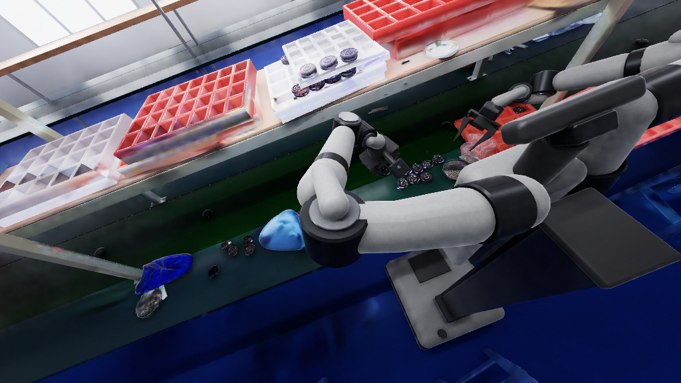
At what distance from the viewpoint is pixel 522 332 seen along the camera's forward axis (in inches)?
46.52

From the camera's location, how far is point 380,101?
134.6 cm

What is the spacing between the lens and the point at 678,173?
1126 mm

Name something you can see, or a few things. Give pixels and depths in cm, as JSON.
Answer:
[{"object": "white compartment tray", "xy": [63, 175], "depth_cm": 64.4}, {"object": "red compartment tray", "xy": [159, 124], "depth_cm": 62.7}]

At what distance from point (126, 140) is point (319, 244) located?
0.750 m

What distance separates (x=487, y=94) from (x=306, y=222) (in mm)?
1389

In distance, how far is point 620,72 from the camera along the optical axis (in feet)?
1.565

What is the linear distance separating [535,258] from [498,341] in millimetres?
1184

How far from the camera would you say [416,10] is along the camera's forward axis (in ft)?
2.096

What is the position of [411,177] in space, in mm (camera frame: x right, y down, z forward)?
(331, -66, 984)

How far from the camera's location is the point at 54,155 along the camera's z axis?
70.5 centimetres

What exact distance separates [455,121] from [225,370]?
2039 millimetres

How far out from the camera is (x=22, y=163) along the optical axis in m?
0.722

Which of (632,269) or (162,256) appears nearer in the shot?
(632,269)

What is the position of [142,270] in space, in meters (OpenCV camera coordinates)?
(-0.917, 0.365, 0.986)

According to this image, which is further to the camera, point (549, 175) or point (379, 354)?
point (379, 354)

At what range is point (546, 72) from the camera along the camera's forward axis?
1.921 ft

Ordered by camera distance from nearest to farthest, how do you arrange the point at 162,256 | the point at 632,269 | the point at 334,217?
1. the point at 334,217
2. the point at 632,269
3. the point at 162,256
